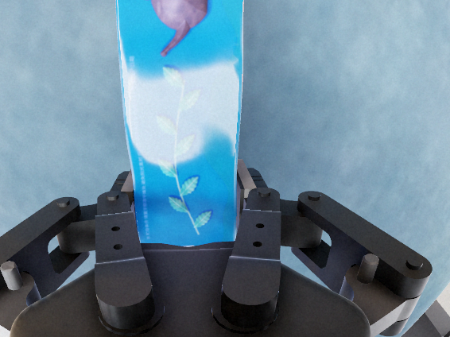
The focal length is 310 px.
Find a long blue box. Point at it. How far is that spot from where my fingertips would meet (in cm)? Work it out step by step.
Where the fingertips would meet: at (188, 182), depth: about 15.3 cm
Long blue box: at (180, 138), depth: about 11.6 cm
Forward = object depth - fingertip depth = 11.6 - 15.3 = -3.7 cm
Right of the fingertips: about -0.3 cm
Down from the fingertips: about -2.4 cm
Total distance = sqrt(forward^2 + right^2 + down^2) = sqrt((-3.7)^2 + (-0.3)^2 + (-2.4)^2) = 4.4 cm
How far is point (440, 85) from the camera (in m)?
0.205
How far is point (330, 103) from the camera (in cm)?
21.2
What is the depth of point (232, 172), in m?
0.120
